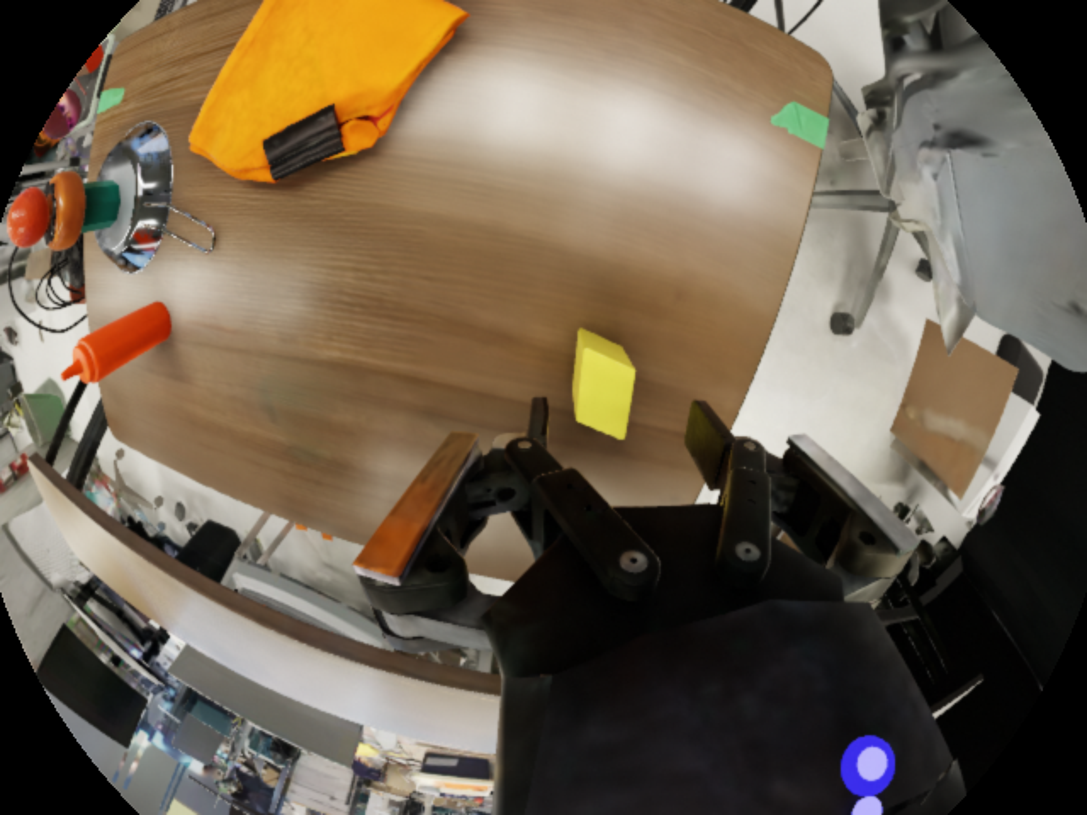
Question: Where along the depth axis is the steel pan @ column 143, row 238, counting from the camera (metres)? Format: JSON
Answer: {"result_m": 0.174}

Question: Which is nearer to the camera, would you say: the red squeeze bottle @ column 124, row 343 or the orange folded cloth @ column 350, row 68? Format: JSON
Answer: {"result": "orange folded cloth"}

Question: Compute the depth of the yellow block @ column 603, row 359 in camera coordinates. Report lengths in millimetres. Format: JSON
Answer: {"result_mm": 185}

